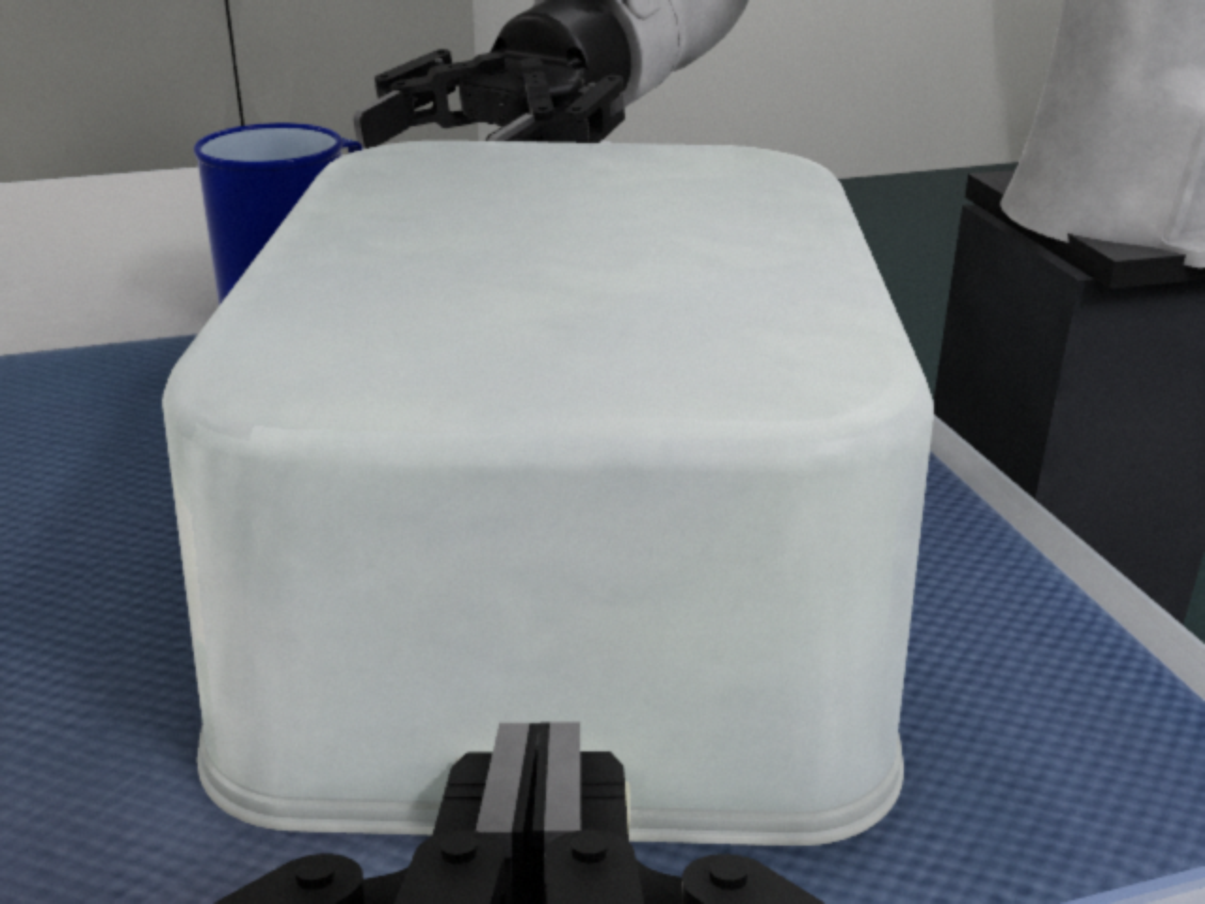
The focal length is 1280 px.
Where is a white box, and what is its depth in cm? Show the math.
Location: (718, 428)
Opposite edges: (171, 478), (924, 500)
Size in the image = √((924 - 171)² + (500 - 478)²) = 753 px
True size ≈ 17.5 cm
Distance = focal length × true size / size in the image = 1280 × 17.5 / 753 = 29.7 cm
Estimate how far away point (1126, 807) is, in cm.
34.2
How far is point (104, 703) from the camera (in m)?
0.375
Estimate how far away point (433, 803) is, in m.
0.329
